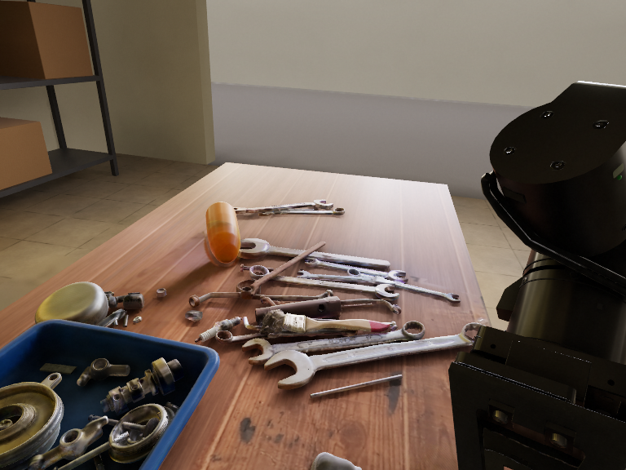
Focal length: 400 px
- viewer distance to the heavy spanner located at (264, 247): 60.0 centimetres
- nearest to cam (the point at (542, 242)|the long steel pin located at (373, 381)): the point at (542, 242)
- more distant of the point at (594, 290) / the large silver combination wrench located at (329, 361): the large silver combination wrench located at (329, 361)
- d_depth(the camshaft located at (161, 379), the point at (505, 194)): 13.7 centimetres
- the point at (601, 183) z-depth: 17.2 centimetres
- the point at (494, 285) z distance from camera: 179.2 centimetres
- the point at (147, 372) camera distance: 34.1 centimetres
- the point at (575, 456) distance from lens: 15.7 centimetres
